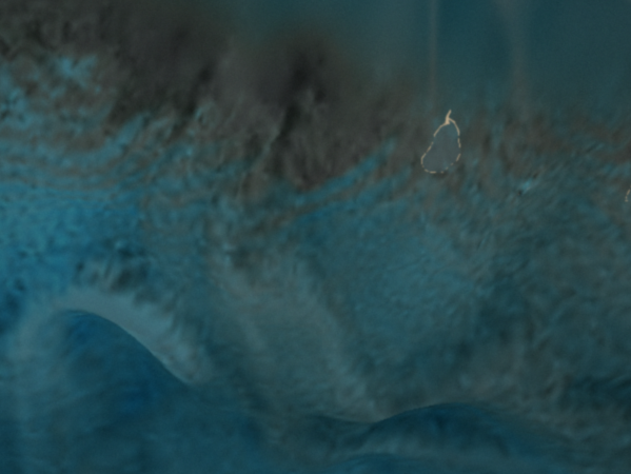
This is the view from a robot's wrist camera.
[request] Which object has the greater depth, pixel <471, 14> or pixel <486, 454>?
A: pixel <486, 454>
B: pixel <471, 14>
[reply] B: pixel <471, 14>
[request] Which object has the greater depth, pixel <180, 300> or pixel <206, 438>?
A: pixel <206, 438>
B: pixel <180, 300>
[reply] B: pixel <180, 300>
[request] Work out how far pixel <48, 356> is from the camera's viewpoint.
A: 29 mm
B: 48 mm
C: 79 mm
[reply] C: 79 mm
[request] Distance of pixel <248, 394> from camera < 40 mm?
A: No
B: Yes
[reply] A: No
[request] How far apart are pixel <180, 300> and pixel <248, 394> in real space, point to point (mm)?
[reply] 18 mm
